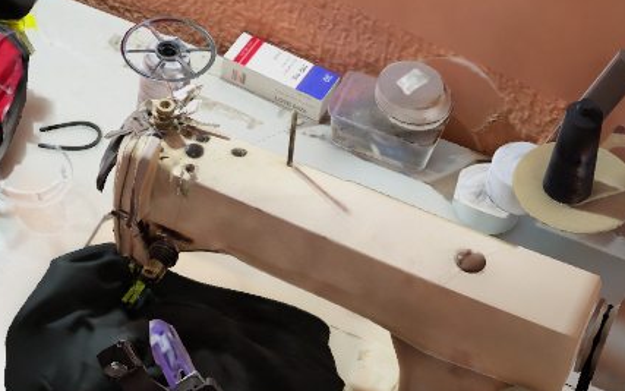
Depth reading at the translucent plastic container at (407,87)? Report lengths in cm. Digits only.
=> 253
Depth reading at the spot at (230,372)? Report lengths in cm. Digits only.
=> 232
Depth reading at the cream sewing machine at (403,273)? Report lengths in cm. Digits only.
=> 225
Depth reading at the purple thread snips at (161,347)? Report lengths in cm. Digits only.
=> 228
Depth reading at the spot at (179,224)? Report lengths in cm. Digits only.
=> 232
